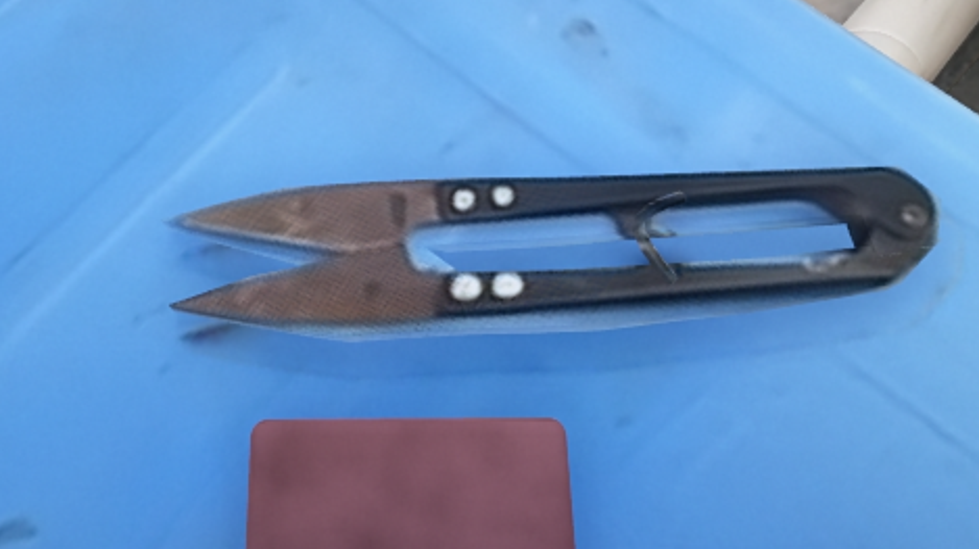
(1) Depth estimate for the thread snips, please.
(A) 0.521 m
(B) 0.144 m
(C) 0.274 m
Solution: B
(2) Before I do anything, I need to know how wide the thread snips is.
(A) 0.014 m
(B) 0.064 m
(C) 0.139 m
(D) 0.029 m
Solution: D
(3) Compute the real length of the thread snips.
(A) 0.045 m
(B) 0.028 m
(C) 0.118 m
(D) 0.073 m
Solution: C
